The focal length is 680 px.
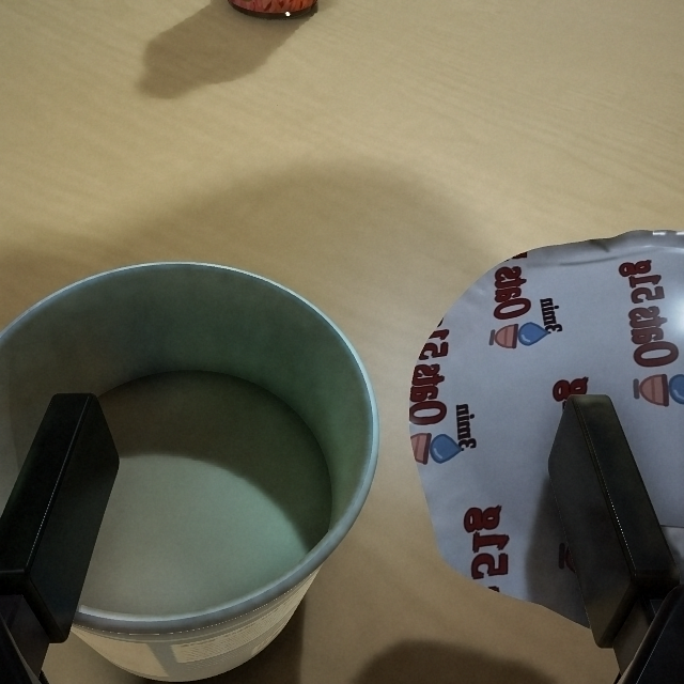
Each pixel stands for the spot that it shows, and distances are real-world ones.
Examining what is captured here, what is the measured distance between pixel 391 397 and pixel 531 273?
3.73 inches

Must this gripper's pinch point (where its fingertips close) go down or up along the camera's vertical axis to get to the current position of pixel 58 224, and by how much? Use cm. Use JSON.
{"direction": "up", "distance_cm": 6.0}

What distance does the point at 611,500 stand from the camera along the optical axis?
0.104 metres

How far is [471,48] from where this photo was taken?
434 millimetres

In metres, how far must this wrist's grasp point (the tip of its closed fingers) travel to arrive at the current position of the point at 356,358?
0.019

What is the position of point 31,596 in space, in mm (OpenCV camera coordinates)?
(-45, 37, 98)

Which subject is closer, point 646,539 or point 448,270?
point 646,539

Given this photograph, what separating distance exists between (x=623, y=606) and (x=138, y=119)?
1.116ft

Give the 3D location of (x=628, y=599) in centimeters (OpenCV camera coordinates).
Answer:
(4.1, 3.7, 9.7)

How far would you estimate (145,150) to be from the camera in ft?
1.125

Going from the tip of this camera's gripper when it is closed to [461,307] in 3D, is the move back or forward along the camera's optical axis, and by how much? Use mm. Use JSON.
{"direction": "forward", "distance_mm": 30}

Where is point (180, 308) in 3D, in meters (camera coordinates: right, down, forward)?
(-0.042, -0.009, 0.176)

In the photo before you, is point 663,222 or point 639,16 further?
point 639,16

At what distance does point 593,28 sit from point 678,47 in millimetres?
56

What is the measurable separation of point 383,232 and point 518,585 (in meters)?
0.209

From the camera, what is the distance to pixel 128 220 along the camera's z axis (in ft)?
1.008

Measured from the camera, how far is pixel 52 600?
0.104 m

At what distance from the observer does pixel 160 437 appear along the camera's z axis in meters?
0.181

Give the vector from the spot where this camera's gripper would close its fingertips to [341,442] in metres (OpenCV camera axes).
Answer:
(0.002, 0.017, 0.030)

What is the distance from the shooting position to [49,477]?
0.352 ft

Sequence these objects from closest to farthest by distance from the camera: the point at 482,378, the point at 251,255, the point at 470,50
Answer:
1. the point at 482,378
2. the point at 251,255
3. the point at 470,50

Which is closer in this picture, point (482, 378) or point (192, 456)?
point (482, 378)

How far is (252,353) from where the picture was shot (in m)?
0.187

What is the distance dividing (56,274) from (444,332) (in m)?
0.188

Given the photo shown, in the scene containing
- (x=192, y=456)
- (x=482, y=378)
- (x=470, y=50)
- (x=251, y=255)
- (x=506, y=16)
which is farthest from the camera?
(x=506, y=16)

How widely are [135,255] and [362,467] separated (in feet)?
0.622

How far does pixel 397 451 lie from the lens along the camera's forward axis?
0.775 ft
